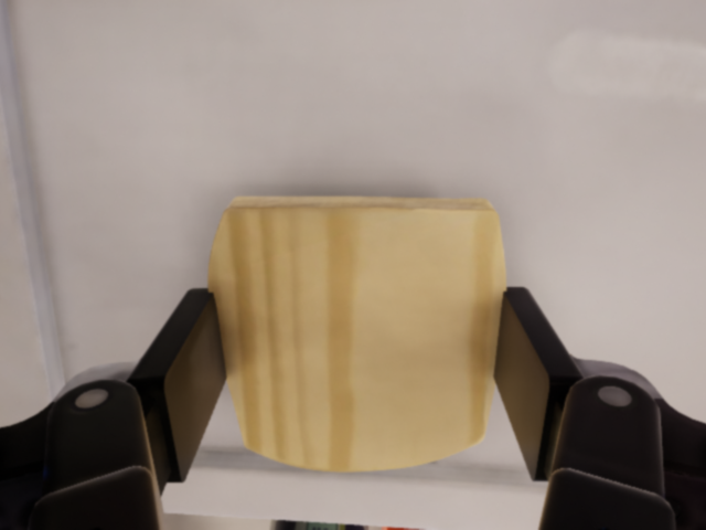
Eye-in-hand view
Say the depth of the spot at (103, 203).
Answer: Around 13.4 cm
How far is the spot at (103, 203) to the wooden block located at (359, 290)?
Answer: Around 6.9 cm
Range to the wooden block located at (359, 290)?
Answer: Around 11.4 cm
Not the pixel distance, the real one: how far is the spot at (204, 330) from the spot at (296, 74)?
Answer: Around 6.0 cm
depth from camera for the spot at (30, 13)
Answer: Around 11.7 cm
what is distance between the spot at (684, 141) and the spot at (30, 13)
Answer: Around 15.0 cm
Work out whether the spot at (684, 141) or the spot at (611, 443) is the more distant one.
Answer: The spot at (684, 141)
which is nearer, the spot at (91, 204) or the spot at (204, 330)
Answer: The spot at (204, 330)
